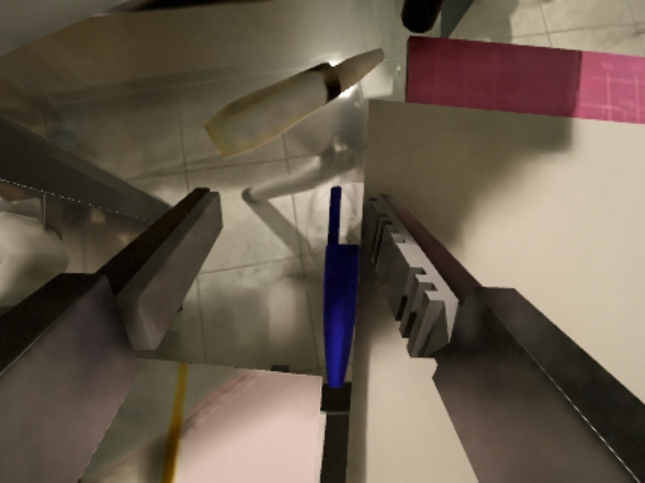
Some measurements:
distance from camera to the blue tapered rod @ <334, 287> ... 81 mm
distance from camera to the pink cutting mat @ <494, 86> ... 102 mm
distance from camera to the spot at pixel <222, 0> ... 76 mm
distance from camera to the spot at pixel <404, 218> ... 66 mm
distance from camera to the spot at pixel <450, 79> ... 101 mm
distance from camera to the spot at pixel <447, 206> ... 94 mm
